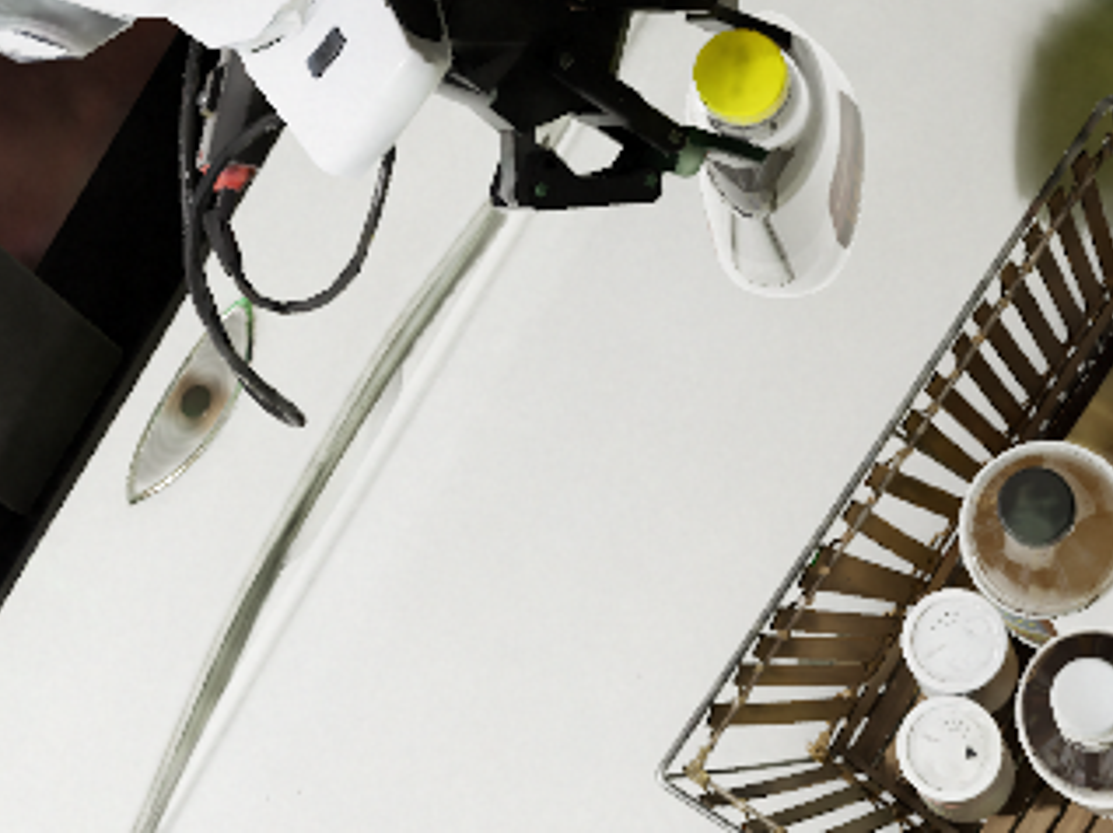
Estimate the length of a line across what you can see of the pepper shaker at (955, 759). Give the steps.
True size ≈ 3.9 cm
Endpoints: (910, 782), (1000, 737)
Apparent size = √((1000 − 910)² + (782 − 737)²) = 101 px
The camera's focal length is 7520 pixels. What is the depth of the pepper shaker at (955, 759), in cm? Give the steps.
Depth = focal length × true size / apparent size = 7520 × 3.9 / 101 = 290.4 cm
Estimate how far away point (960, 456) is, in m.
3.014
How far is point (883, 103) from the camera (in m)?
3.098
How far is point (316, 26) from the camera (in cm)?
262.7
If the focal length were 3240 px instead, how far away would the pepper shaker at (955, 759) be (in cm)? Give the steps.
Depth = focal length × true size / apparent size = 3240 × 3.9 / 101 = 125.1 cm
